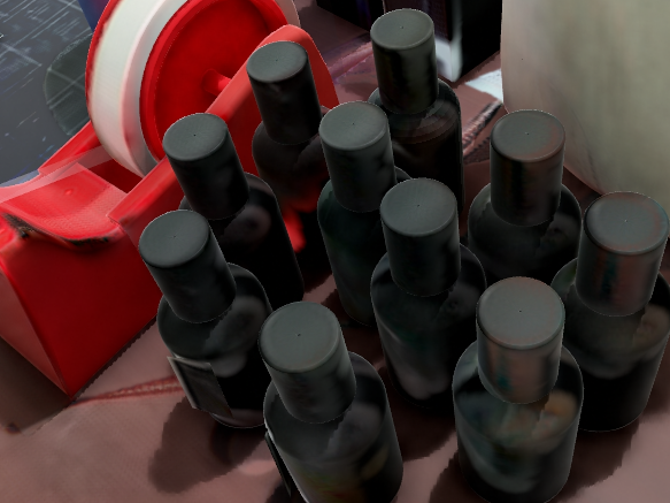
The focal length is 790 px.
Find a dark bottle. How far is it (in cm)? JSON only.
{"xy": [530, 414], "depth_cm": 20.5}
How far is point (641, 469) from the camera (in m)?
0.250
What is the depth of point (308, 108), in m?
0.266
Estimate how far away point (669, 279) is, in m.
0.288
